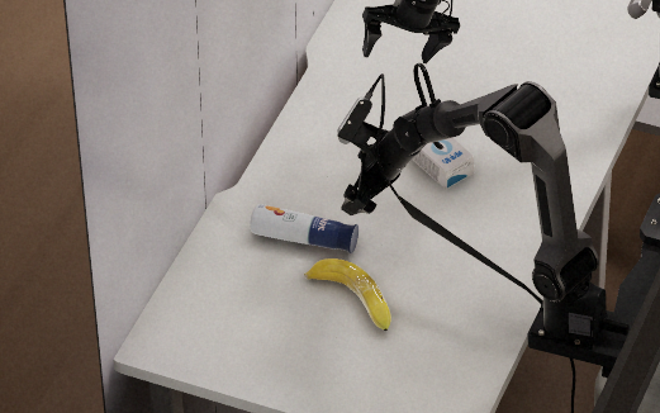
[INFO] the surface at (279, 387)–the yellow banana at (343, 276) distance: 24cm
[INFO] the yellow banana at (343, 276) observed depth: 446cm
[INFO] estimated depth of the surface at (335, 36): 492cm
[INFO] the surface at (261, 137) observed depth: 480cm
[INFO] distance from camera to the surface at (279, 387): 433cm
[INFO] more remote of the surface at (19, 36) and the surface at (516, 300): The surface at (19, 36)
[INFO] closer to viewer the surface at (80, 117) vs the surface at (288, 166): The surface at (80, 117)
